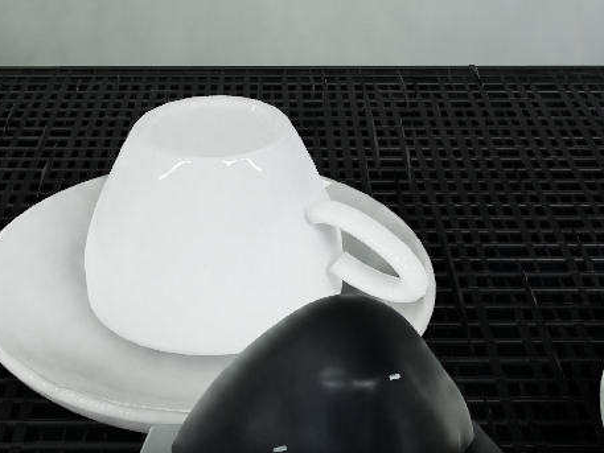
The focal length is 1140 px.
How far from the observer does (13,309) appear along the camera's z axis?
288 mm

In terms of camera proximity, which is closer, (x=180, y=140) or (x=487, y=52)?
(x=180, y=140)

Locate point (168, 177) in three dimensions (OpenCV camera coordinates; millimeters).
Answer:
(-32, -12, 271)

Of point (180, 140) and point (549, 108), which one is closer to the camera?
point (180, 140)

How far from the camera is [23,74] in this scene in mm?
453

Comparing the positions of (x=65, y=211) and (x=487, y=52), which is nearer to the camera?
(x=65, y=211)

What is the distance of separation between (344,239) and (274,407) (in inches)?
6.96

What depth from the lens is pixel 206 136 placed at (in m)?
0.284

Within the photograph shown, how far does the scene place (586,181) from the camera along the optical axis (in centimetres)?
38.3

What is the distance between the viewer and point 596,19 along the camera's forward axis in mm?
464

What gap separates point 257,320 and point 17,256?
0.235 ft

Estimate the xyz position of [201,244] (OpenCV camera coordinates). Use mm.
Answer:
(-24, 4, 272)

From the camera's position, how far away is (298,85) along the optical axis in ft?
1.470

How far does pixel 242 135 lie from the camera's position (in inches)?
11.19

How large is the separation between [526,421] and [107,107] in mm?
217

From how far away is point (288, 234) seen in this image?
0.279m

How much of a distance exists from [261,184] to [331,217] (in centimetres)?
1.9
